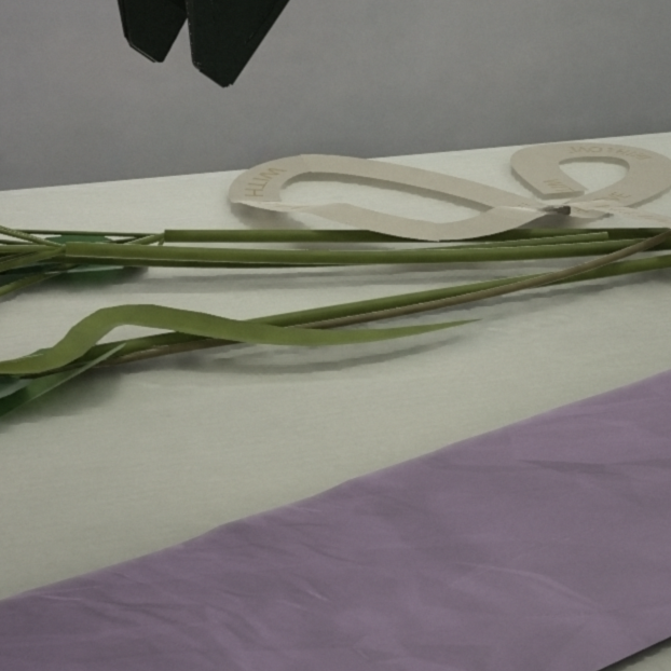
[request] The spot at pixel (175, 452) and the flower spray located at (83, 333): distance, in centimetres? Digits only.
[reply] 7.1
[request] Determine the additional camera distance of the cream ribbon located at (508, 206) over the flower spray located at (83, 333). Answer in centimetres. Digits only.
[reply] 17.3
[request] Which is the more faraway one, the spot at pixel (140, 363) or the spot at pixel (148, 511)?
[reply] spot at pixel (140, 363)
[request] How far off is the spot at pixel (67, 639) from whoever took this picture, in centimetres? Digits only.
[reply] 53.7
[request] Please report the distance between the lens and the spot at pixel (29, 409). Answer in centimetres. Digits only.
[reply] 69.8
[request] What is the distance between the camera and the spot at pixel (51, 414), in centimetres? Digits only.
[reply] 69.4
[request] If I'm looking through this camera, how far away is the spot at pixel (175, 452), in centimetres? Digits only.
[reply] 66.7
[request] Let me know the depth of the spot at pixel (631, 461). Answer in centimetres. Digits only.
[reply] 63.5
